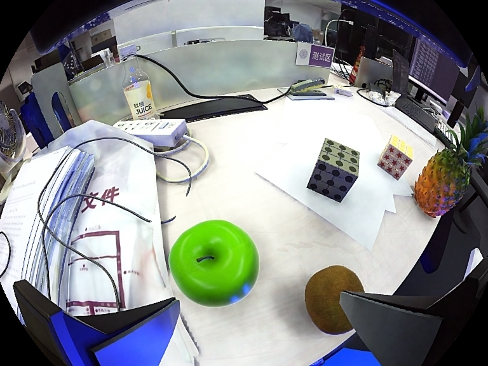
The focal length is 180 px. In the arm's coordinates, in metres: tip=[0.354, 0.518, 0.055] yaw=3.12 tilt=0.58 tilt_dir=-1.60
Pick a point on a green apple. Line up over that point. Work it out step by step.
Green apple: at (221, 266)
Spot straight below the gripper: (250, 311)
Offset right in the picture ≈ -0.024 m
Offset up in the picture ≈ 0.032 m
Picture right, in the arm's axes = (cos(yaw), sin(yaw)) = (cos(3.12), sin(3.12)) = (-1.000, 0.022)
Picture up, in the arm's axes = (-sin(yaw), cos(yaw)) = (-0.022, -1.000)
Move = offset right × picture right + offset up × picture up = -0.024 × (-1.000, 0.022) + 0.032 × (-0.022, -1.000) = (0.023, -0.033) m
New position = tip + move = (0.354, 0.518) + (0.023, -0.033) = (0.377, 0.485) m
Distance to move = √(0.023² + (-0.033)²) = 0.040 m
Lined up already (within 0.02 m)? 0.040 ≥ 0.02, so no
